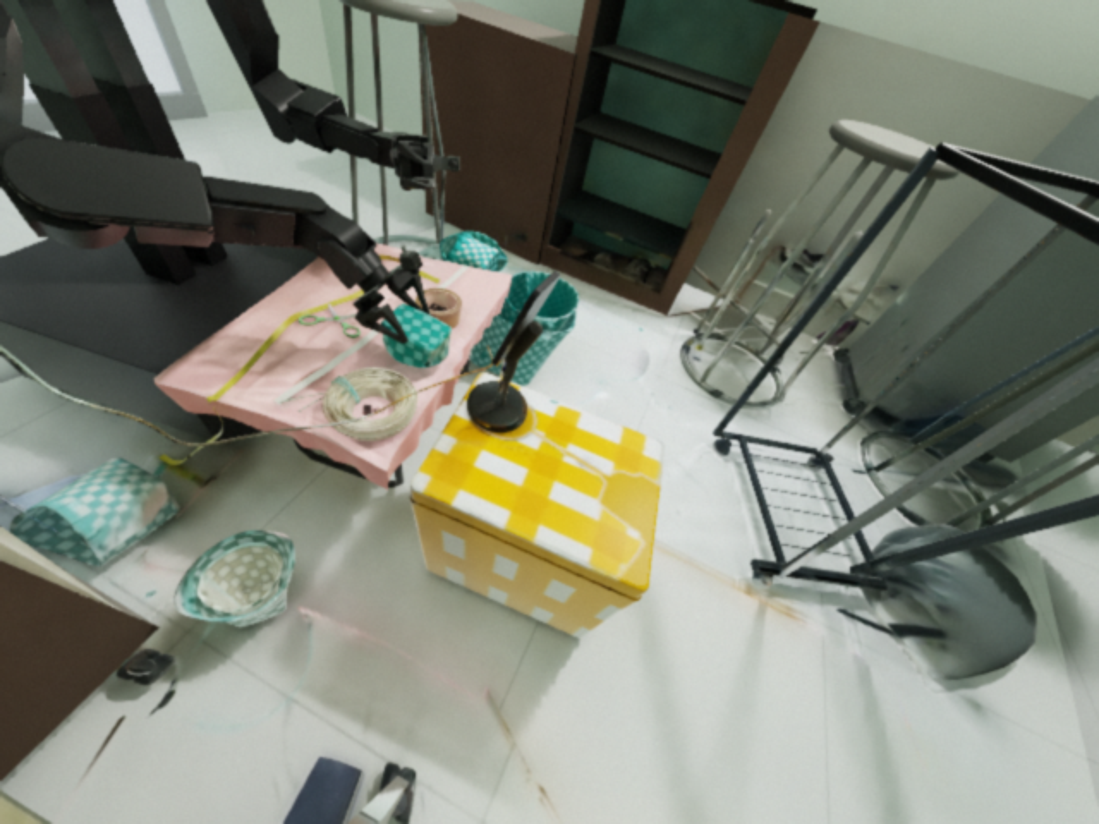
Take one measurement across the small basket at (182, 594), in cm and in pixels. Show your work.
Real size ≈ 16.2 cm
Edges: (190, 566), (288, 585)
Apparent size = √((288 - 190)² + (585 - 566)²) = 100 px
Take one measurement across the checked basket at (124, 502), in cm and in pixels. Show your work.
Real size ≈ 15.2 cm
Edges: (73, 482), (116, 554)
Apparent size = √((116 - 73)² + (554 - 482)²) = 84 px
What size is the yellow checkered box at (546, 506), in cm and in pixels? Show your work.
Real size ≈ 37.4 cm
Edges: (427, 453), (652, 554)
Apparent size = √((652 - 427)² + (554 - 453)²) = 247 px
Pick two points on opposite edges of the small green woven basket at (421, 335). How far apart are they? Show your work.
Real size ≈ 10.8 cm
Edges: (407, 365), (429, 314)
Apparent size = √((429 - 407)² + (365 - 314)²) = 56 px
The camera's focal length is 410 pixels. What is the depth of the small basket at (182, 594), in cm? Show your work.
Depth = focal length × real size / apparent size = 410 × 16.2 / 100 = 66.4 cm
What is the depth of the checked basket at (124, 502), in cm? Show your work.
Depth = focal length × real size / apparent size = 410 × 15.2 / 84 = 74.2 cm
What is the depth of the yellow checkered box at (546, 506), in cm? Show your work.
Depth = focal length × real size / apparent size = 410 × 37.4 / 247 = 62.1 cm
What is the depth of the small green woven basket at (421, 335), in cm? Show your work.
Depth = focal length × real size / apparent size = 410 × 10.8 / 56 = 79.1 cm
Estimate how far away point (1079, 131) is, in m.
1.038
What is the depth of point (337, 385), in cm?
69.7
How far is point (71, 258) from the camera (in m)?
0.913
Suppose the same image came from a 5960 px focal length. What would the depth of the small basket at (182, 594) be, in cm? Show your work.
Depth = focal length × real size / apparent size = 5960 × 16.2 / 100 = 965.5 cm
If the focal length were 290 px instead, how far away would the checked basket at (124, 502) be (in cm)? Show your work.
Depth = focal length × real size / apparent size = 290 × 15.2 / 84 = 52.5 cm
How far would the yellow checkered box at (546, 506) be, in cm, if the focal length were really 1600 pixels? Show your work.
Depth = focal length × real size / apparent size = 1600 × 37.4 / 247 = 242.3 cm
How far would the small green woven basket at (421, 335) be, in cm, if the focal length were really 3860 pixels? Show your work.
Depth = focal length × real size / apparent size = 3860 × 10.8 / 56 = 744.4 cm
